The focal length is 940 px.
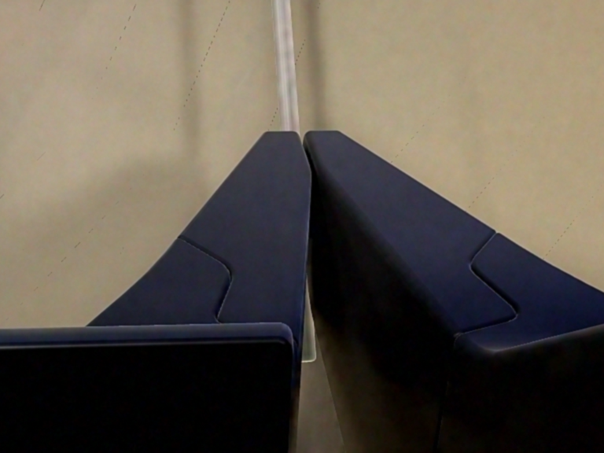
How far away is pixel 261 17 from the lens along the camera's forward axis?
15.2 cm

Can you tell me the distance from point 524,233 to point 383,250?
7.6cm

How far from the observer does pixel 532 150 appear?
151 mm

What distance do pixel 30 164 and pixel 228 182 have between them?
63 mm

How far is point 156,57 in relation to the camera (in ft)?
0.489

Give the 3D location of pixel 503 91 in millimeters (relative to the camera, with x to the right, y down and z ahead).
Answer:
(32, -22, 153)

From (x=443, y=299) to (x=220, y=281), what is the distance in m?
0.016

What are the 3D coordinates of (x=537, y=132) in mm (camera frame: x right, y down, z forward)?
(37, -15, 152)

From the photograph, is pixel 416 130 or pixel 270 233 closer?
pixel 270 233

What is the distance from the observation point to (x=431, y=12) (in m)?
0.155

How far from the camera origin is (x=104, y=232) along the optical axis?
0.464 ft

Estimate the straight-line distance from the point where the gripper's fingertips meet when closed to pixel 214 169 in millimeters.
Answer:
35

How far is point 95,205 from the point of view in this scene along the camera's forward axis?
0.142m

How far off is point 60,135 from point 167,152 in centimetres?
1.7

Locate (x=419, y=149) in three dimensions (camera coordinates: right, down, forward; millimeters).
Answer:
(18, -12, 149)

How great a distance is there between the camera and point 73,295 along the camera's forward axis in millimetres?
139

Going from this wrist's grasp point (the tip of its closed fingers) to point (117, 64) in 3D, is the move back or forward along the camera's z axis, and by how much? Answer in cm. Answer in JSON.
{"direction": "forward", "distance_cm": 3.5}

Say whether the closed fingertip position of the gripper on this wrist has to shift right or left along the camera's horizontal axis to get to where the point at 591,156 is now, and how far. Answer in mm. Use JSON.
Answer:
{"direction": "right", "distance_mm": 47}

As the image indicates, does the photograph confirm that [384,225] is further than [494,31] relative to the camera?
No

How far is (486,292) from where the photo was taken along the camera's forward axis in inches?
2.71

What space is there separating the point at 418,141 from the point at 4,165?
0.064 metres

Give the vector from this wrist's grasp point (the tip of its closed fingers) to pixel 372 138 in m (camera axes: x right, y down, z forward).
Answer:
(0.012, -0.008, 0.036)

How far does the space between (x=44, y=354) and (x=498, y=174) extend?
0.121 m

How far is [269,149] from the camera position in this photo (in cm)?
10.1
